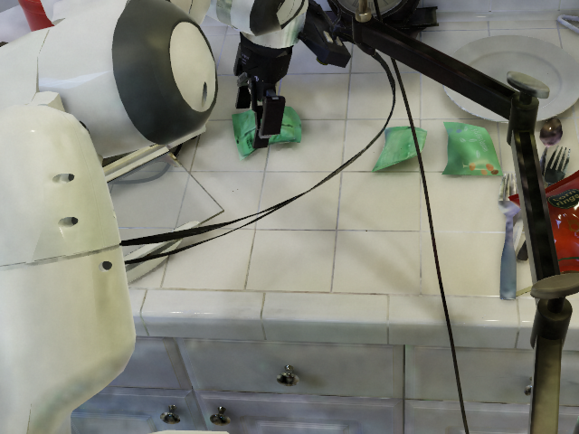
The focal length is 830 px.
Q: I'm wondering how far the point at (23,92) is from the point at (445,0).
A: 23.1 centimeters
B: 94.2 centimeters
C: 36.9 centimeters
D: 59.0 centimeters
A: B
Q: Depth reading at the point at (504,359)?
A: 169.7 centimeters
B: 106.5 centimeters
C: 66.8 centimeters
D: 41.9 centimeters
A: B
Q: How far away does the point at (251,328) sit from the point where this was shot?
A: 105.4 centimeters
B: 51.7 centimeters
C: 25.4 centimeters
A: A
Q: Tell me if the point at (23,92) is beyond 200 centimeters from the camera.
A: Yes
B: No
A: B
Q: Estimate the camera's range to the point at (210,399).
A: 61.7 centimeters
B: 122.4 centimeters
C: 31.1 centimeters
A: B
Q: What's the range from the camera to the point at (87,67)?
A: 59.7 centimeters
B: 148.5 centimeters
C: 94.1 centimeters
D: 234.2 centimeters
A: A
